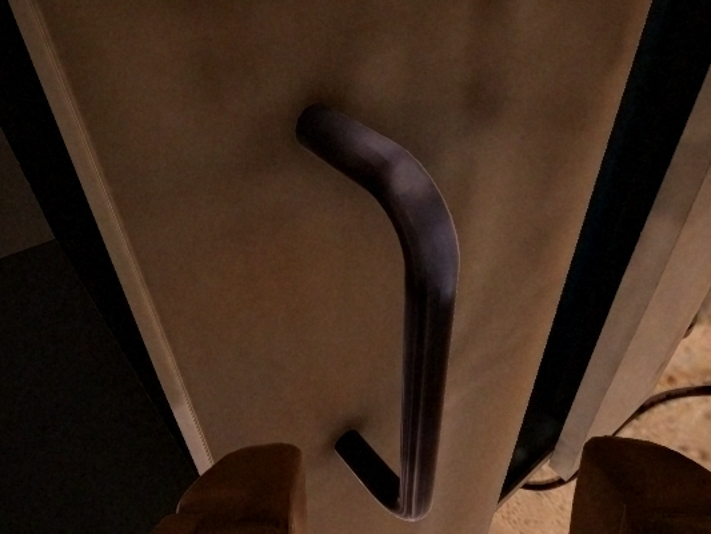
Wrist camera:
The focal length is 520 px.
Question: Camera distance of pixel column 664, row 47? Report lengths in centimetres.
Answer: 32.3 cm

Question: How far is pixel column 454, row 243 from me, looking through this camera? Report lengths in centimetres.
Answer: 7.0 cm

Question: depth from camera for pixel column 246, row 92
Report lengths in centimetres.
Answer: 7.4 cm

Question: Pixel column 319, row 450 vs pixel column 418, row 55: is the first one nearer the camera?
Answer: no

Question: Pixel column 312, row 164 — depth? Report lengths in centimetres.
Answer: 8.7 cm

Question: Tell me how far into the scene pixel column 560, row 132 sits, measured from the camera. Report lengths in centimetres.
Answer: 13.4 cm

